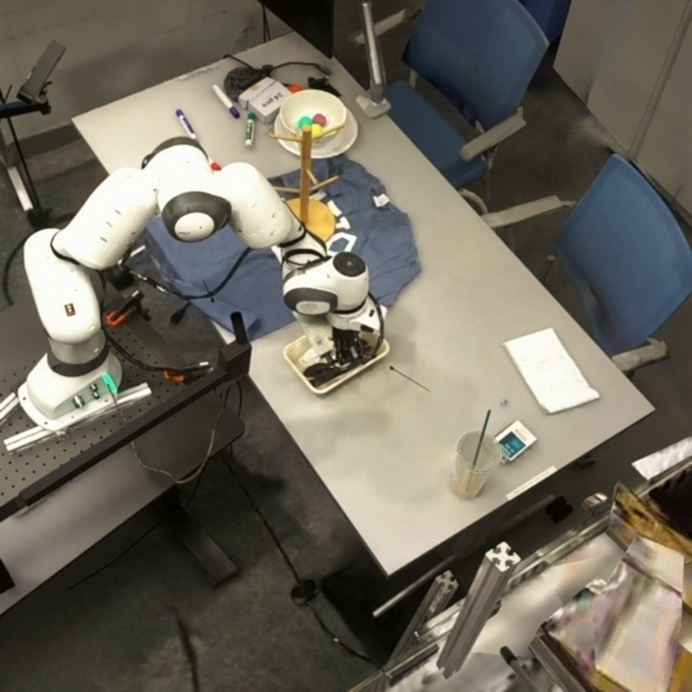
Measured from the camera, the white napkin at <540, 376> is 2.44 m away.
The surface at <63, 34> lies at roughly 3.28 m from the camera.
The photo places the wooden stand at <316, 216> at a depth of 2.65 m.
